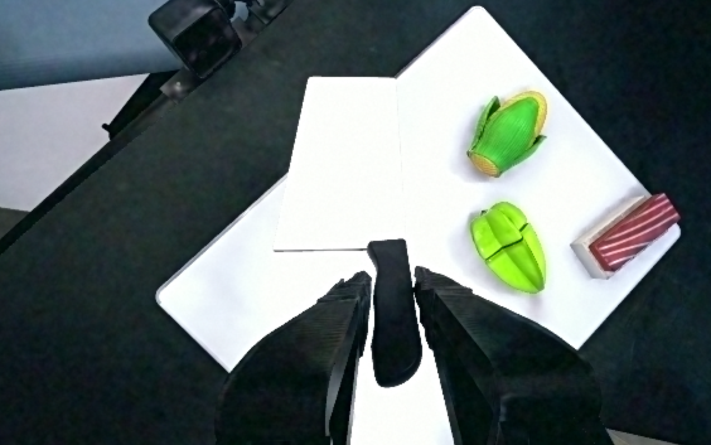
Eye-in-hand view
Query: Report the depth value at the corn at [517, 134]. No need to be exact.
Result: 0.28 m
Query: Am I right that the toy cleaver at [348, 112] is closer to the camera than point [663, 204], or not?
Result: yes
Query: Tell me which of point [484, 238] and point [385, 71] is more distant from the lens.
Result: point [385, 71]
